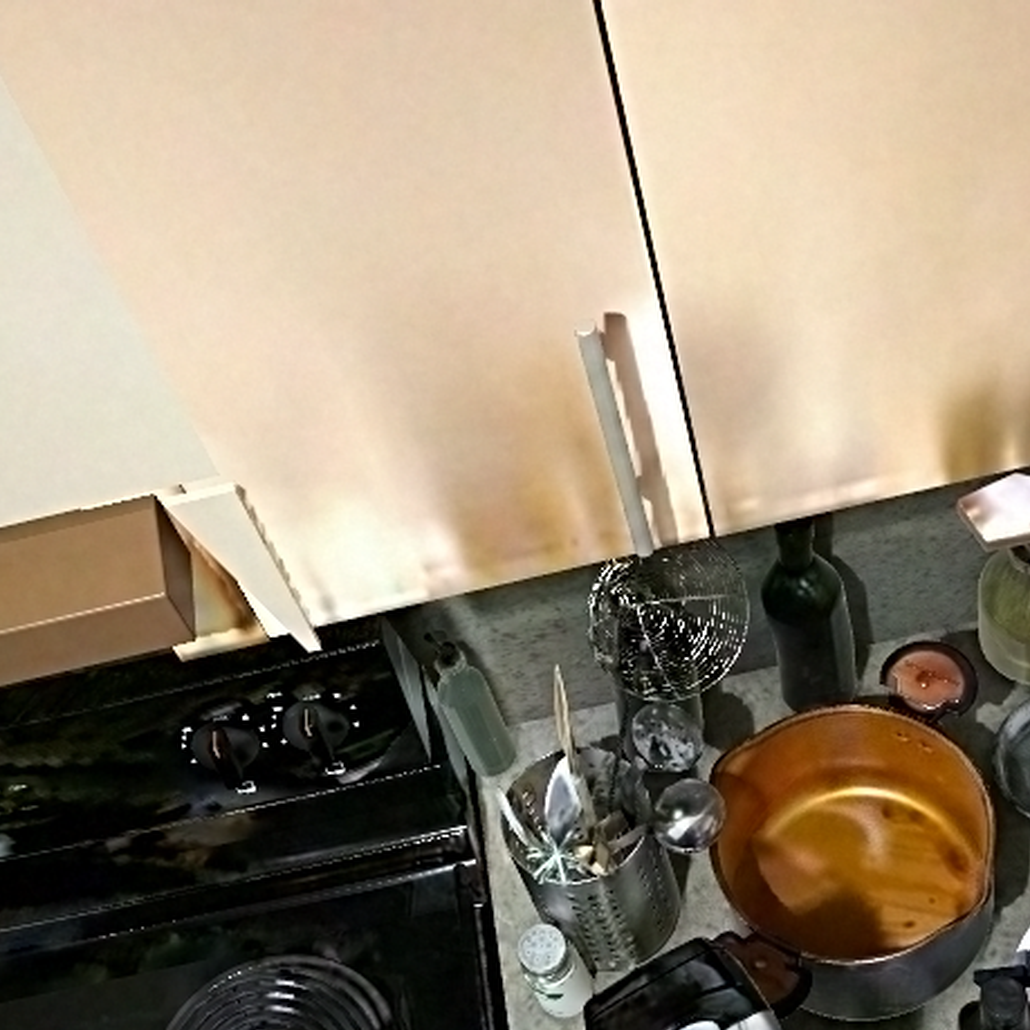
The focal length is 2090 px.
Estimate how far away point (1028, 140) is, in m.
1.008
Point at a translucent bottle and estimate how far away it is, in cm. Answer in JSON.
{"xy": [472, 732], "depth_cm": 179.8}
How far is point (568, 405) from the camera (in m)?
1.124
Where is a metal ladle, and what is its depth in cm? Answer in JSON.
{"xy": [678, 822], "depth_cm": 158.9}
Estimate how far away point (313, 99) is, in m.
0.922
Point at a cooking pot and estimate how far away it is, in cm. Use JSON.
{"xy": [900, 842], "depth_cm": 176.4}
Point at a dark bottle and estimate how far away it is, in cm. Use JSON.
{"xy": [811, 622], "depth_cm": 169.6}
